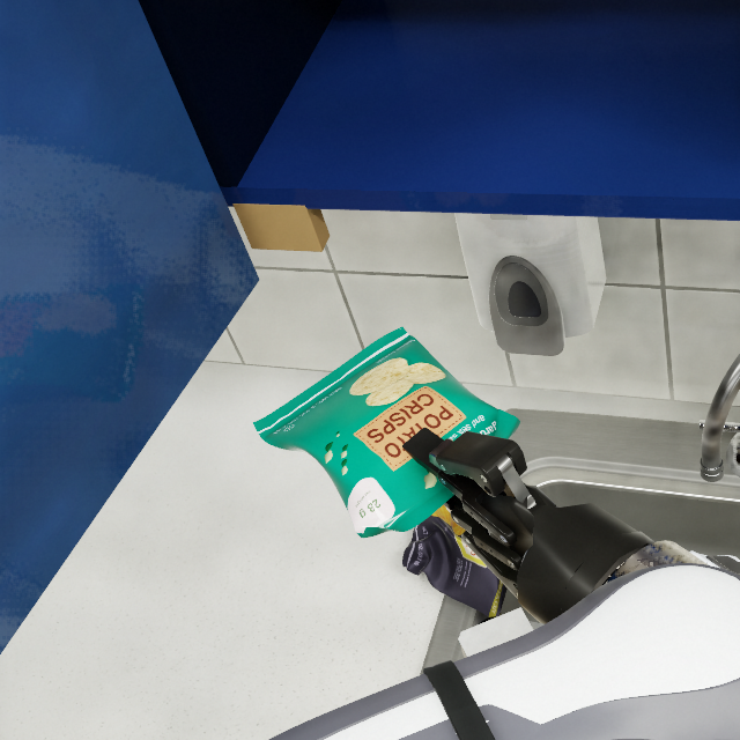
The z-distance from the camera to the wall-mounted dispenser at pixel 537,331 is 1.25 metres.
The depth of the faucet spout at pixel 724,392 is 1.06 metres.
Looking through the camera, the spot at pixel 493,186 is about 0.79 metres away.
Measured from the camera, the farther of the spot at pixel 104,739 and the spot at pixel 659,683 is the spot at pixel 104,739.
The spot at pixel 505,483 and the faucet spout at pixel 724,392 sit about 0.47 metres from each other.
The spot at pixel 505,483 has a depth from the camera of 0.66 metres.
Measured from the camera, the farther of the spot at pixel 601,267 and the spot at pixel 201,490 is the spot at pixel 201,490.
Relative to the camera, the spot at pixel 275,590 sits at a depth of 1.40 metres.
